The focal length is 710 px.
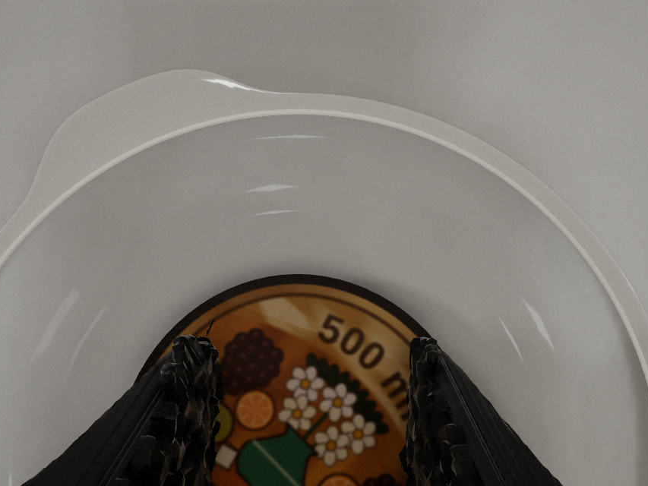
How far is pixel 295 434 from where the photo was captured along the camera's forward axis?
12.9 centimetres

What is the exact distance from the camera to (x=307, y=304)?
0.445ft

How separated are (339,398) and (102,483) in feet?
0.240

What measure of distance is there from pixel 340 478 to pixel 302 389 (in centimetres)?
1.7

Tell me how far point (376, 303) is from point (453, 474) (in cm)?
6.8

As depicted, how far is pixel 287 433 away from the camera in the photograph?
0.129 meters

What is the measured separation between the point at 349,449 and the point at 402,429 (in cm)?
1.0

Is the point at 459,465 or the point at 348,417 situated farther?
the point at 348,417

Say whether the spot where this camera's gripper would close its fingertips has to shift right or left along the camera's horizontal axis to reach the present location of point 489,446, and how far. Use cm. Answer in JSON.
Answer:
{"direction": "right", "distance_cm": 1.8}

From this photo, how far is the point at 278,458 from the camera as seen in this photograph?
0.419 ft

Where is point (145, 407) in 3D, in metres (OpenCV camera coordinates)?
(-0.019, 0.017, 0.076)

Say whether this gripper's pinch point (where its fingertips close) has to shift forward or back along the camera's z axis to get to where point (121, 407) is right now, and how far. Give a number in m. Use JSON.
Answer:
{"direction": "back", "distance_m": 0.025}

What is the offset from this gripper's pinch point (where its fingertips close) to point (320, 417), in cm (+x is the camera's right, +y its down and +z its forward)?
(0.1, 1.3, 2.9)

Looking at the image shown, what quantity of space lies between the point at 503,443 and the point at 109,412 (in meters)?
0.040

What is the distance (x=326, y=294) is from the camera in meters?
0.136

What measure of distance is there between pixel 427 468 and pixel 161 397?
0.031m

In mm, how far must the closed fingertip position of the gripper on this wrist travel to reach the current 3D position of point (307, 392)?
32

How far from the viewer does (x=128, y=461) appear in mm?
65

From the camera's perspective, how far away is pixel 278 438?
0.129 metres

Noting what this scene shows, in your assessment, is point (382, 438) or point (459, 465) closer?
point (459, 465)

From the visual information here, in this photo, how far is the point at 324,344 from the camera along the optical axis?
0.439 feet

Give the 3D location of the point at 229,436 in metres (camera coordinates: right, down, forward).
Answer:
(-0.017, 0.035, 0.129)

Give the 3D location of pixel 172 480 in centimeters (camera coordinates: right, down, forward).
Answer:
(-1.6, 2.5, 7.6)

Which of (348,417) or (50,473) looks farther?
(348,417)

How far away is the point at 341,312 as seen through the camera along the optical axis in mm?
135
